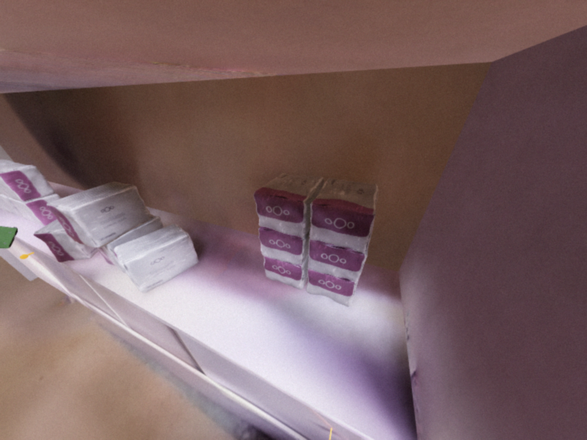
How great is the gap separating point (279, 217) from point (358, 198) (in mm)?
106

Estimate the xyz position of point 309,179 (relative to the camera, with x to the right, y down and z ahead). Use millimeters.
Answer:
(25, -63, 285)

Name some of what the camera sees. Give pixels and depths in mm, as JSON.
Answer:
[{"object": "white pack", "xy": [17, 179], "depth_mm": 426}]

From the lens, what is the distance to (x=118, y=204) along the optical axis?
0.319m

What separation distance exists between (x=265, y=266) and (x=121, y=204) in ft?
0.923

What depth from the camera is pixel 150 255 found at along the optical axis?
0.294 metres

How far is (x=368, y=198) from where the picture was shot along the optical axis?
232mm

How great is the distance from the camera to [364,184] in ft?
0.884

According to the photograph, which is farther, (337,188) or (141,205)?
(141,205)

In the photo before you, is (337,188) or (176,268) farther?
(176,268)

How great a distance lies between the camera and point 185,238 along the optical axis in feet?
1.078

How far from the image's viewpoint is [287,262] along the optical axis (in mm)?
295

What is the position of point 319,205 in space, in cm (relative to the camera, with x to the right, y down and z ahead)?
(3.2, -1.7, 22.0)

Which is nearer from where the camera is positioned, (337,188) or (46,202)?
(337,188)

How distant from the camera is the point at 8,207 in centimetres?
52.2

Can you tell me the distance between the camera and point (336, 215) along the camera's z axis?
0.700ft

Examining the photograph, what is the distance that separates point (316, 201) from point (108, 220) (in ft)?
1.172

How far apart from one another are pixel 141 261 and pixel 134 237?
0.097m
